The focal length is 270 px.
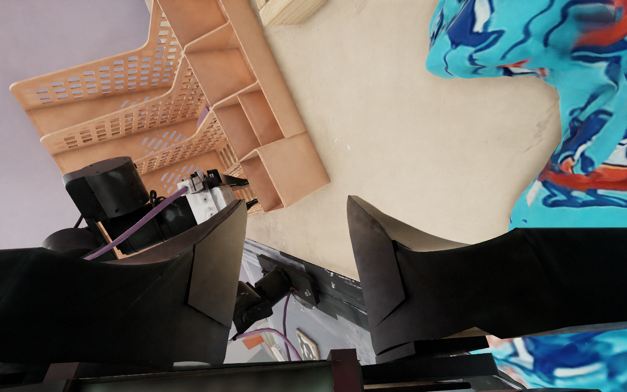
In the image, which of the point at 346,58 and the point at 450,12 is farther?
the point at 346,58

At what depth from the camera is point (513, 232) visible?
0.118ft

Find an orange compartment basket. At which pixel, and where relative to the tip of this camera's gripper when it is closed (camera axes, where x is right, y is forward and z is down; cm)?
(265,106), offset (-6.1, 23.6, -12.7)

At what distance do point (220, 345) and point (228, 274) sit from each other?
2.8cm

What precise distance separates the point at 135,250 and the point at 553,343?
442 millimetres

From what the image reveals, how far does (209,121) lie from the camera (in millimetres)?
408

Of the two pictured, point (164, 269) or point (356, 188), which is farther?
point (356, 188)

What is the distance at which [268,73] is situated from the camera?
35.4cm

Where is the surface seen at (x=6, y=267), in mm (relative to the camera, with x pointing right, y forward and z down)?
(-37, 32, 9)

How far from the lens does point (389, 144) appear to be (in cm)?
29.6

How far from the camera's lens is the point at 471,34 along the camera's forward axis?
14.6 centimetres

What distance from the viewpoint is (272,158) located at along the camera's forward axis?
336 millimetres

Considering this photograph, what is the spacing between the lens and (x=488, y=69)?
0.537 ft

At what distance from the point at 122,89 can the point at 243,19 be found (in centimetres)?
32.9

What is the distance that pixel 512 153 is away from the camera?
21.9cm

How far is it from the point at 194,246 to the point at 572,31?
7.67 inches

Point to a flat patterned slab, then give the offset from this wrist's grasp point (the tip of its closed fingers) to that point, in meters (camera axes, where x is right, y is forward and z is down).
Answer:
[308, 350], offset (-0.006, 0.579, 0.421)

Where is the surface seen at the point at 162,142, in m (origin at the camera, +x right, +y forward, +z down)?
(-0.319, 0.560, -0.113)

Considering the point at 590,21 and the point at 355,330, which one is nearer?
the point at 590,21
